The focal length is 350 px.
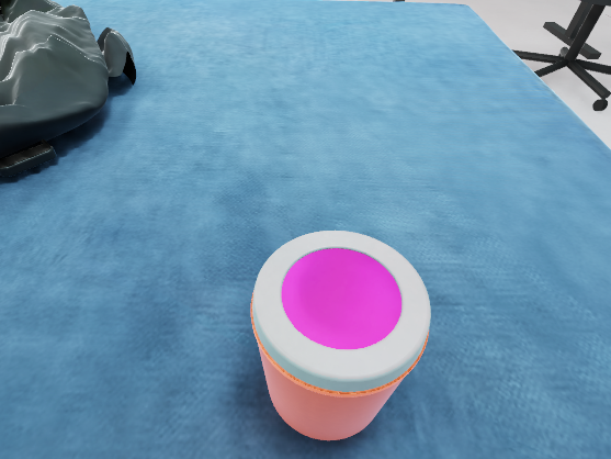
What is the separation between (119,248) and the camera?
16.4cm

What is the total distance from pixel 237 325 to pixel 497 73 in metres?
0.31

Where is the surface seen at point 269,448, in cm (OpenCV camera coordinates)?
(-1.2, 6.9, 11.0)

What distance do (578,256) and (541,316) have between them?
0.152ft

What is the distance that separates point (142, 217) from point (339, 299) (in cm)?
13.2

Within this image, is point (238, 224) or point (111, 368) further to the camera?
point (238, 224)

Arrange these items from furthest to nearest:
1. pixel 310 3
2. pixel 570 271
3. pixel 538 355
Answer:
1. pixel 310 3
2. pixel 570 271
3. pixel 538 355

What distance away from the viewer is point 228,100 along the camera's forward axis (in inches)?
10.59

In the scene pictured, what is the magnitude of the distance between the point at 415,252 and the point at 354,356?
104 millimetres

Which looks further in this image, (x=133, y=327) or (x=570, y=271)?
(x=570, y=271)

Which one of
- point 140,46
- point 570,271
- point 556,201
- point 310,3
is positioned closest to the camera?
point 570,271

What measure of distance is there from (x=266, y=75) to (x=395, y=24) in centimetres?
19.1

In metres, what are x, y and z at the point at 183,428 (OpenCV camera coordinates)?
(-0.040, 0.065, 0.113)

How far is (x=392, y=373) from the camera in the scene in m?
0.07

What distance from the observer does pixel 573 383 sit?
0.13 m

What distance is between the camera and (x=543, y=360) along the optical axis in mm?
134

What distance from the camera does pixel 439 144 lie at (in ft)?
0.77

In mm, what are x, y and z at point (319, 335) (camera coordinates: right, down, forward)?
(3, 24, 80)

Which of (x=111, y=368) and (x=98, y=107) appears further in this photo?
(x=98, y=107)

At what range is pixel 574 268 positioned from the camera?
0.17 metres

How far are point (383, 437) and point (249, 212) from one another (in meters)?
0.12

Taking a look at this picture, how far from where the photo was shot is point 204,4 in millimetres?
437

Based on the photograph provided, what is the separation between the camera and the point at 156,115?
250mm
